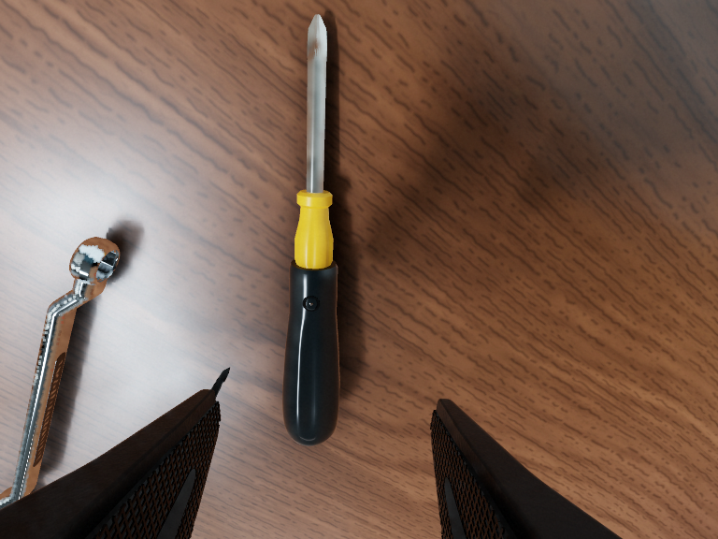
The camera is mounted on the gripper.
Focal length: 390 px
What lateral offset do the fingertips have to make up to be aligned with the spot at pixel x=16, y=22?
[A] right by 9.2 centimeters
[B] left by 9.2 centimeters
B
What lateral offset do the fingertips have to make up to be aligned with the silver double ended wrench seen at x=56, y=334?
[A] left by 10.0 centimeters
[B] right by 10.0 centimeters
A
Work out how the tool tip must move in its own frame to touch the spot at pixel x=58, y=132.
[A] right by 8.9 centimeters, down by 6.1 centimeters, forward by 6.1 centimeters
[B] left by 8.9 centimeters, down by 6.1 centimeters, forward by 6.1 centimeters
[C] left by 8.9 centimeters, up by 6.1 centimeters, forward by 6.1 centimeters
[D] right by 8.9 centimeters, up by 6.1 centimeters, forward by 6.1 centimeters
C
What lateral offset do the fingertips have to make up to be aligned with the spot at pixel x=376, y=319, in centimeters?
right by 1.6 centimeters
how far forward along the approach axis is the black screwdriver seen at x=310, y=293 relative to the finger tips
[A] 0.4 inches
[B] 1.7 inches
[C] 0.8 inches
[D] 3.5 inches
B
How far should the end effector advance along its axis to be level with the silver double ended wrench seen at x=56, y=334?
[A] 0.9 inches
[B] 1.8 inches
B
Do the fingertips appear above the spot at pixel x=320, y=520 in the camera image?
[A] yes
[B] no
A
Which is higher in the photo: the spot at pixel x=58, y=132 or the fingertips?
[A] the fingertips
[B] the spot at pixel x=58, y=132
B
